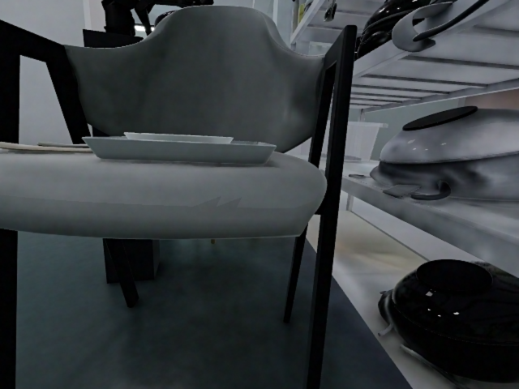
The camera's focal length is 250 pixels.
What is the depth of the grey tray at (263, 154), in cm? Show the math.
Real span: about 19.4 cm
Opposite edges: (89, 146), (272, 153)
Apparent span = sqrt((272 - 89)^2 + (153 - 146)^2) = 183 px
Distance from the camera = focal length * real span / apparent span = 250 * 19.4 / 183 = 26.5 cm
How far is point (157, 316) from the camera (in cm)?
66.9
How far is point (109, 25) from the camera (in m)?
0.684
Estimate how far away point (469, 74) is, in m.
0.869
